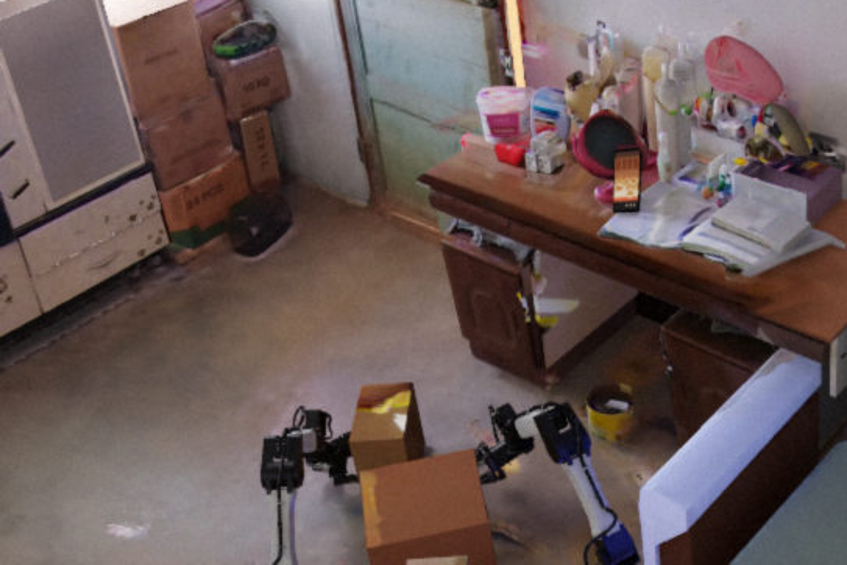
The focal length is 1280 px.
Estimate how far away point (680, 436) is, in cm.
338.0
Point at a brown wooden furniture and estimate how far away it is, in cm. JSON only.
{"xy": [503, 306], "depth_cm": 359.8}
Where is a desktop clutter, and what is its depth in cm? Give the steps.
Pixel: (735, 172)
Edges: (658, 139), (842, 173)
Size in the image = sqrt((842 - 658)^2 + (173 - 139)^2) = 187 px
True size: about 46.3 cm
Depth = focal length * true size / size in the image = 1280 * 46.3 / 187 = 316.9 cm
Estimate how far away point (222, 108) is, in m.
4.513
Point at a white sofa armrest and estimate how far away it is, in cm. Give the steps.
Pixel: (685, 489)
Edges: (697, 432), (740, 471)
Size in the image = sqrt((740 - 697)^2 + (471 - 432)^2) = 58 px
True size: about 12.0 cm
Depth = focal length * true size / size in the image = 1280 * 12.0 / 58 = 264.8 cm
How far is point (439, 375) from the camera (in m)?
3.857
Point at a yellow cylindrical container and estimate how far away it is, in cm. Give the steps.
Pixel: (620, 411)
Edges: (612, 382), (612, 441)
Size in the image = 441 - 382 = 59 px
True size: about 17.0 cm
Depth = focal length * true size / size in the image = 1280 * 17.0 / 59 = 368.8 cm
